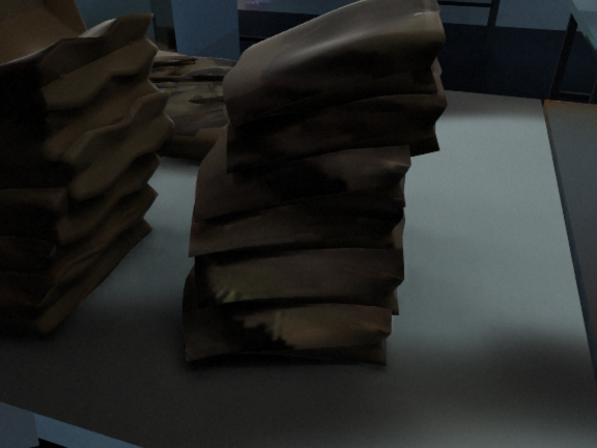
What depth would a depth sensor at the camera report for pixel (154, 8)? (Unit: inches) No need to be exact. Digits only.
61
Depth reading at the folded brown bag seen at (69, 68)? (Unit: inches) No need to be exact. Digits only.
24
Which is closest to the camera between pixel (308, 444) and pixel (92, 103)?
pixel (308, 444)
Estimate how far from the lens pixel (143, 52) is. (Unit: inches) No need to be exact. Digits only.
29
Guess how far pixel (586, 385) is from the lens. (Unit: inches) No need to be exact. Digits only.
24
